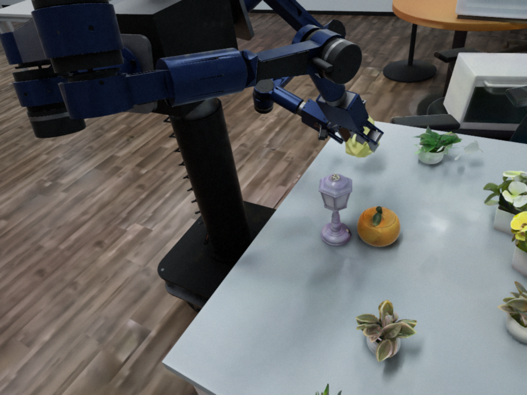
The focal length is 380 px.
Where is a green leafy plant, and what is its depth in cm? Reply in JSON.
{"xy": [429, 143], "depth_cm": 106.3}
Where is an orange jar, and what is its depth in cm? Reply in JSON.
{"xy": [392, 233], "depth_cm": 87.1}
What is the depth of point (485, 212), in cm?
94.6
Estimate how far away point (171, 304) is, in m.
1.772
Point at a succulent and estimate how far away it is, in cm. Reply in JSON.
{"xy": [383, 328], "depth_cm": 67.5}
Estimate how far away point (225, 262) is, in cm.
141.9
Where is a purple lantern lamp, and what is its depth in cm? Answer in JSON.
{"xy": [333, 193], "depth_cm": 82.0}
